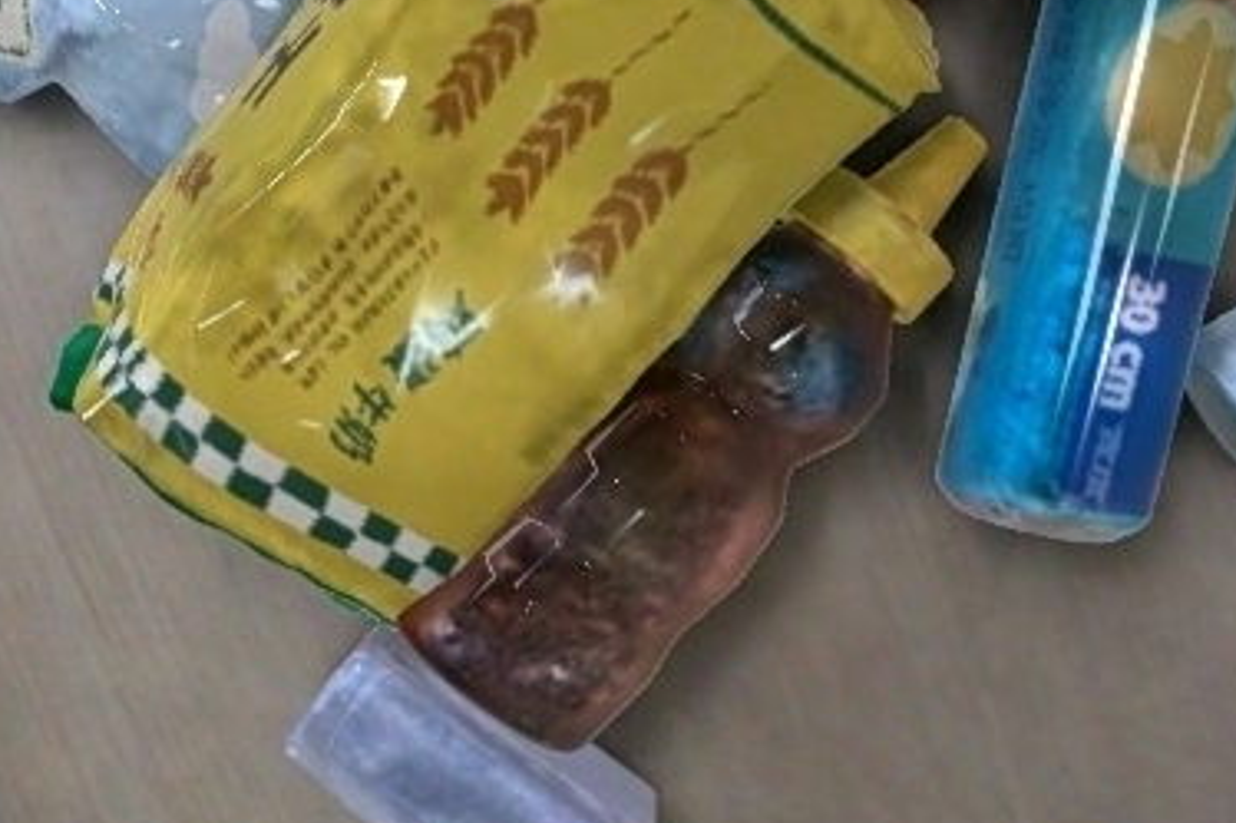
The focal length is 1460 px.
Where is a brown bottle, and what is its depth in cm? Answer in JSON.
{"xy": [695, 418], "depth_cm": 30.1}
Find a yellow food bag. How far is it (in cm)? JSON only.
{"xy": [695, 64], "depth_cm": 26.3}
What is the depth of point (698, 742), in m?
0.37
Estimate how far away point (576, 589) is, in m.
0.31
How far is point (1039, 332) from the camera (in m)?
0.30
